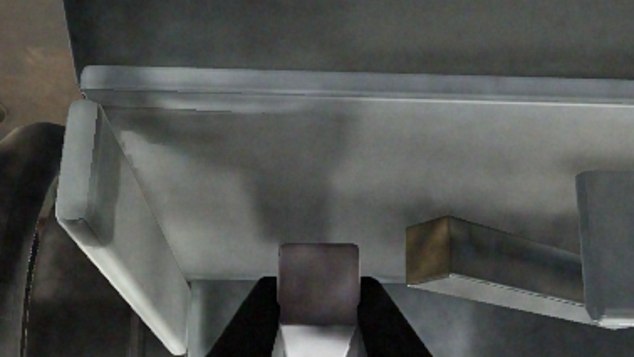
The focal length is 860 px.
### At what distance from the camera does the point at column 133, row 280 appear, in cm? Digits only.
11.6

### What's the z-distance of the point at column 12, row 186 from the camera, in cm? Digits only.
23.7

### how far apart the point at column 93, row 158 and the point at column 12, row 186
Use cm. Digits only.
15.7

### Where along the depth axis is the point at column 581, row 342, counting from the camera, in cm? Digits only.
18.1

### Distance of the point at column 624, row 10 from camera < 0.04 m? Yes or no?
No.

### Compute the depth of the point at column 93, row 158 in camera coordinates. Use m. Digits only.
0.091

